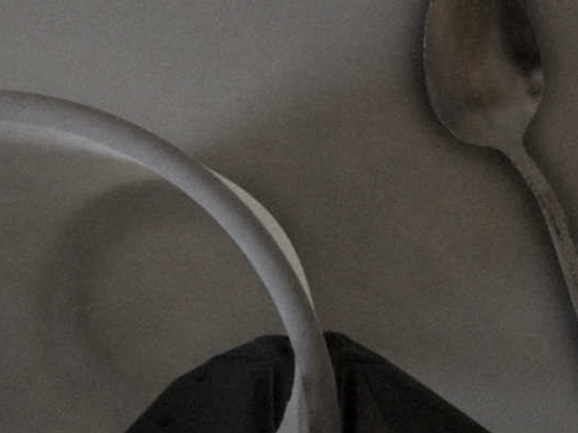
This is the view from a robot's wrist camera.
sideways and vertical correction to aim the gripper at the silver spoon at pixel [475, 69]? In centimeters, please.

right: 6.3 centimeters and up: 5.7 centimeters

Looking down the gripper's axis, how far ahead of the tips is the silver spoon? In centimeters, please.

5.4 centimeters

